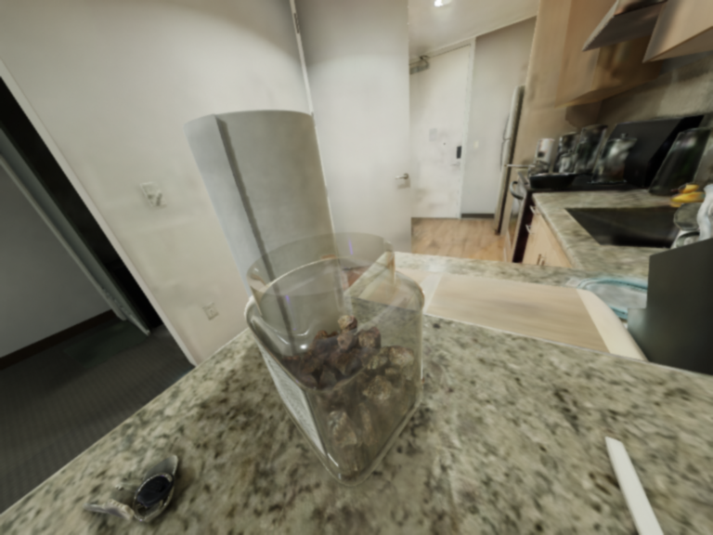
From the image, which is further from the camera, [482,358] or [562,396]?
[482,358]

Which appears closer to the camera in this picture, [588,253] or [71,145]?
[588,253]

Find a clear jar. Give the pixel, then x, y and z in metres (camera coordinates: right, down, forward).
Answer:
(344, 348), at (-0.006, 0.045, 0.119)

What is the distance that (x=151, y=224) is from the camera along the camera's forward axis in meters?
1.131

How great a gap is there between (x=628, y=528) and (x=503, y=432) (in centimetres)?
7.2

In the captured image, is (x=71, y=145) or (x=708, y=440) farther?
(x=71, y=145)

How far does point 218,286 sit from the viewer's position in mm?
1461

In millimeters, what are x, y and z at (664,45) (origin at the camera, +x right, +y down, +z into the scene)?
(1249, -898, 881)

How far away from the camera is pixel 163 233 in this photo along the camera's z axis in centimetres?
117.8

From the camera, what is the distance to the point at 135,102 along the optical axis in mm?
1026

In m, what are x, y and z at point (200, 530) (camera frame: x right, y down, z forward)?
(-0.115, 0.195, 0.161)

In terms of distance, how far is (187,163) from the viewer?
122.7 centimetres

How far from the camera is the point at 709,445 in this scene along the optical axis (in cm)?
16.8

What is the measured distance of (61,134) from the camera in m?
0.865

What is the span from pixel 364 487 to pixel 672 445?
24.5cm

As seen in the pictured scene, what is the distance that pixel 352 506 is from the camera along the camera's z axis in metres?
0.163

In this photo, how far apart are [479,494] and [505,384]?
0.345 feet

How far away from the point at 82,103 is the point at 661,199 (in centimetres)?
259.4
